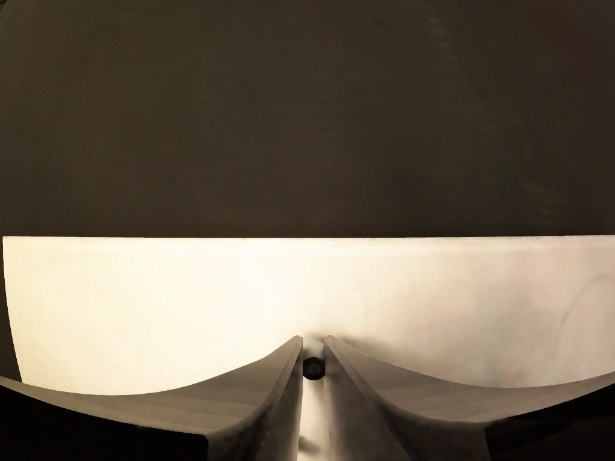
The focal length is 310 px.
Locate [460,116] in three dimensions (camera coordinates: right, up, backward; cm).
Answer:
(7.1, 5.3, -12.7)

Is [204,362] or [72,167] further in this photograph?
[72,167]

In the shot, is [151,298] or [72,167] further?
[72,167]

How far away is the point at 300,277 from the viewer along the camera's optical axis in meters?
0.103

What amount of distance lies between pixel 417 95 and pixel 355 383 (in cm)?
12.7

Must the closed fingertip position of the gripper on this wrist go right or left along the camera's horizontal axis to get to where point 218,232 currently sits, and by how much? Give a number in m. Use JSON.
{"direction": "left", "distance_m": 0.039}

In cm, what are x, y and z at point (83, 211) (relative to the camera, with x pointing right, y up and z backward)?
(-11.1, 0.9, -12.7)

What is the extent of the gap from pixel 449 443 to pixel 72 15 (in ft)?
0.810

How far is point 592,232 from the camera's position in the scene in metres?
0.128

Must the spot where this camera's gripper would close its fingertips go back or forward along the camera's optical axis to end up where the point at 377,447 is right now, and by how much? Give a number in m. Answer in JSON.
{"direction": "back", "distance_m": 0.070}

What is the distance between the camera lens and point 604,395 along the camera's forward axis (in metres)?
0.016

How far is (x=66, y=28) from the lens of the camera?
12.7 centimetres

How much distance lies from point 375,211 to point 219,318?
0.244 ft

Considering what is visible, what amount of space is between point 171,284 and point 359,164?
0.288 feet

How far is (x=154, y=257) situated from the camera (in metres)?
0.104

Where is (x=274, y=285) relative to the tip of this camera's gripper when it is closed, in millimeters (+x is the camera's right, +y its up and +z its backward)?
(-12, 19, -6)

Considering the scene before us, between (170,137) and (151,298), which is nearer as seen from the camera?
(151,298)

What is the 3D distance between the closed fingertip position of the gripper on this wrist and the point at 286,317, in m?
0.013

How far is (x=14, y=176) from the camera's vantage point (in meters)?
0.127

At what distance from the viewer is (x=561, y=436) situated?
0.049 feet

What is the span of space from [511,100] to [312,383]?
0.161 meters

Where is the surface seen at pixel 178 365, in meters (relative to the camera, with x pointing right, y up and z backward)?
(-0.049, -0.051, -0.103)

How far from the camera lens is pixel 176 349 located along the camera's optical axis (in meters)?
0.103

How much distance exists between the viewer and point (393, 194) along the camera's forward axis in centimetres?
12.7

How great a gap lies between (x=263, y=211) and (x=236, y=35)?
0.285ft
